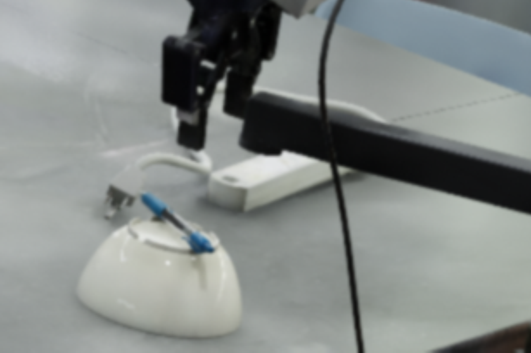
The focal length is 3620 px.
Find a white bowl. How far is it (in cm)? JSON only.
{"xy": [135, 291], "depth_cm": 276.6}
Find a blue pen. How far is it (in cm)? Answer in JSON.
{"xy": [191, 232], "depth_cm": 278.0}
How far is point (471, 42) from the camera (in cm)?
418.3
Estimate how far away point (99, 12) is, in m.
3.639
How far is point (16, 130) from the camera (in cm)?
319.7
